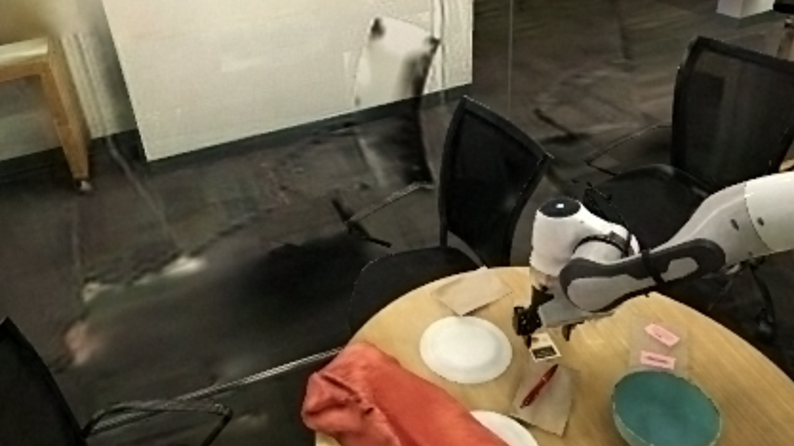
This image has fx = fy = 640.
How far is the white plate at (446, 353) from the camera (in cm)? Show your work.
Real size ≈ 19.0 cm
Edges: (420, 349), (511, 349)
Size in the image = 511 - 420 = 91 px
Distance = focal length · real size / size in the image = 640 · 19.0 / 91 = 133.6 cm
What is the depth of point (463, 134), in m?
1.948
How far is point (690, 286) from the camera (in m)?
2.448
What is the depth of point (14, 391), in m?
1.283
